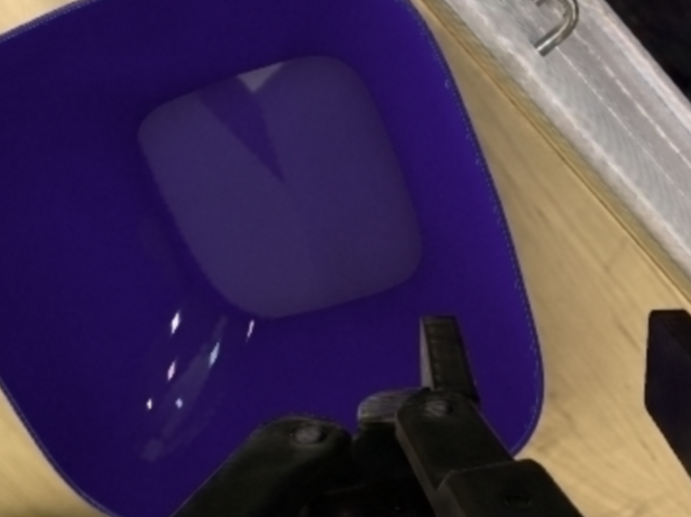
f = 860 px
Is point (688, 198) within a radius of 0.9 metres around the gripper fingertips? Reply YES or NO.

YES

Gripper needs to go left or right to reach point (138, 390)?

Left

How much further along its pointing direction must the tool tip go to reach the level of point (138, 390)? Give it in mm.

172 millimetres

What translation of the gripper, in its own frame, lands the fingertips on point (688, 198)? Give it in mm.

166 millimetres to the right, 57 millimetres down, 359 millimetres forward

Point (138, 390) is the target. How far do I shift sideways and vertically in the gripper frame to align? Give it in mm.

131 millimetres to the left, 93 millimetres down

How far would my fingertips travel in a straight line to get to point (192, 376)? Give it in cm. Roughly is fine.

23 centimetres

